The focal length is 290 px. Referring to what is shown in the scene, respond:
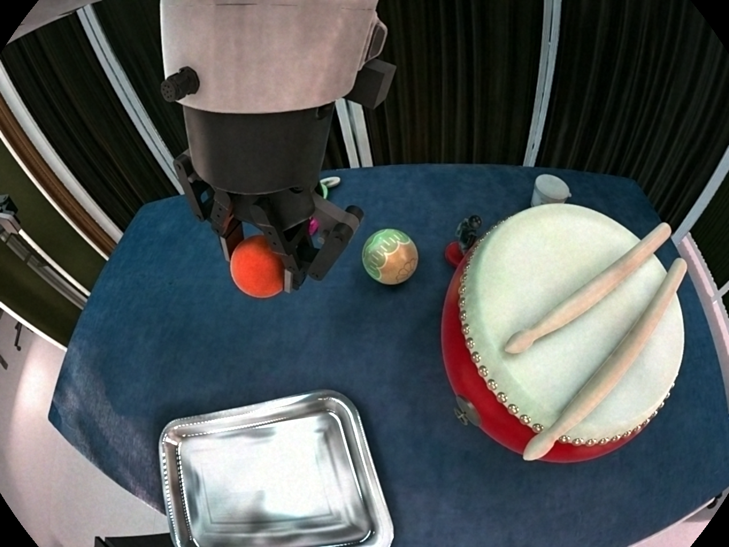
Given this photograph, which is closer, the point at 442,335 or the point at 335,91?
the point at 335,91

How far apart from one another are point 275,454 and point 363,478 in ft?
0.319

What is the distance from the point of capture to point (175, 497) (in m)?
0.222

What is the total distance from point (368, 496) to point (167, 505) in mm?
241

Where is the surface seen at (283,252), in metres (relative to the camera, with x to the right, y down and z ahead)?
(-0.052, -0.013, 0.183)

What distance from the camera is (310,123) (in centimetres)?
11.0

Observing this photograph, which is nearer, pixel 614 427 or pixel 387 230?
pixel 614 427

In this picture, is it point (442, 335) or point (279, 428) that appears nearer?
point (442, 335)

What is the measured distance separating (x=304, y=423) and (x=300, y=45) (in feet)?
1.017

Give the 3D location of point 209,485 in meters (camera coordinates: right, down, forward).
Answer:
(-0.176, 0.240, 0.239)

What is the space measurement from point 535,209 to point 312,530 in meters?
0.375

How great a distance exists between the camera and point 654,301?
0.477ft

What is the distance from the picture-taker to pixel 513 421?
163 mm

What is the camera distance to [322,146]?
134 mm

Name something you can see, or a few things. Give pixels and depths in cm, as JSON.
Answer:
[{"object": "dark figurine", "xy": [467, 235], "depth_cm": 32.1}, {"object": "wooden drumstick", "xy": [565, 307], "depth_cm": 16.0}]

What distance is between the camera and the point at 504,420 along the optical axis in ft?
0.552

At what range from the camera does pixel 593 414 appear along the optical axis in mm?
130

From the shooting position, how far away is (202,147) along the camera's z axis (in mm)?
105
